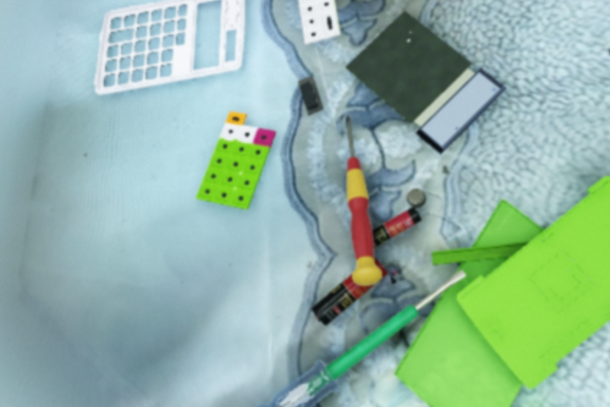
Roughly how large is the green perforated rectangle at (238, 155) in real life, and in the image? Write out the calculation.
Actual size ≈ 5.6 cm
Edge pixels: (221, 204), (249, 127)
Apparent size = √((249 - 221)² + (204 - 127)²) = 82 px
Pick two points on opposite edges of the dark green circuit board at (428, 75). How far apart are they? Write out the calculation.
Actual size ≈ 5.6 cm
Edge pixels: (395, 110), (453, 49)
Apparent size = √((453 - 395)² + (110 - 49)²) = 84 px
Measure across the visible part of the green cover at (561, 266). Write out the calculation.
Actual size ≈ 6.0 cm
Edge pixels: (537, 236), (606, 323)
Apparent size = √((606 - 537)² + (323 - 236)²) = 111 px
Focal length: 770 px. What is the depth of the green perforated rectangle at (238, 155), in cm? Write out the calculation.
Depth = focal length × actual size / apparent size = 770 × 5.6 / 82 = 52.6 cm
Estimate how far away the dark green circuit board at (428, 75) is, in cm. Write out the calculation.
Depth = focal length × actual size / apparent size = 770 × 5.6 / 84 = 51.3 cm
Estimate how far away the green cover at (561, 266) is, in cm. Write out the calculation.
Depth = focal length × actual size / apparent size = 770 × 6.0 / 111 = 41.6 cm
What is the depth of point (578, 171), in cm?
45.7
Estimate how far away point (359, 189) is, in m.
0.463
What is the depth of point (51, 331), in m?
0.490
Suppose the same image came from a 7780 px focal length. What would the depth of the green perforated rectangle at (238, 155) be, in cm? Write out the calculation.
Depth = focal length × actual size / apparent size = 7780 × 5.6 / 82 = 531.3 cm
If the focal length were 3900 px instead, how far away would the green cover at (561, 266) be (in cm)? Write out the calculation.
Depth = focal length × actual size / apparent size = 3900 × 6.0 / 111 = 210.8 cm
